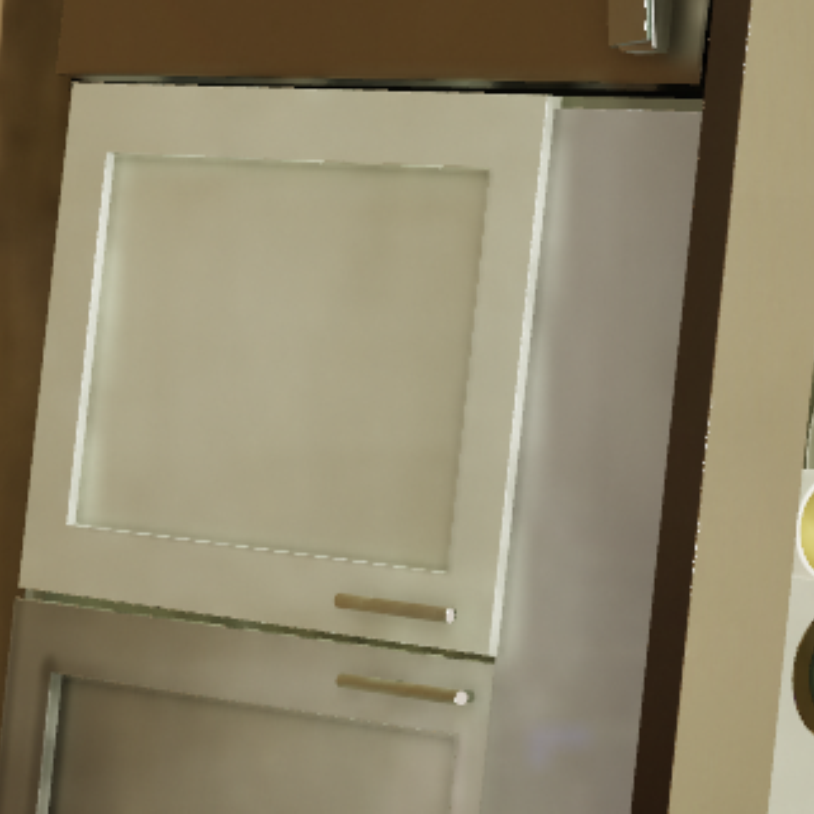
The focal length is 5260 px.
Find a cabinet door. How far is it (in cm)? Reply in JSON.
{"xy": [361, 439], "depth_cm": 402.5}
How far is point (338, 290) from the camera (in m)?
4.063
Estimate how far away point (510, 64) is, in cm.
395.1
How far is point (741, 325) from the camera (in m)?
3.752
